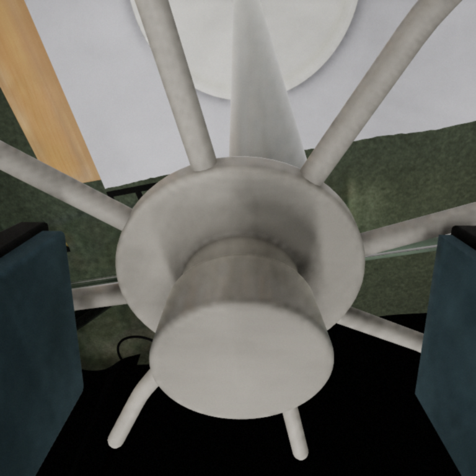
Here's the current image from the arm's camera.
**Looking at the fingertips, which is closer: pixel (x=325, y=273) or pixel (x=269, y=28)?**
pixel (x=325, y=273)

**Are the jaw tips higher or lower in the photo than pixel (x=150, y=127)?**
lower

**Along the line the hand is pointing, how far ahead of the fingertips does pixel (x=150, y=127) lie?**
43.6 cm

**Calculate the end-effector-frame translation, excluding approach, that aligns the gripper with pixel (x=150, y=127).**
left by 10.8 cm, then up by 0.3 cm

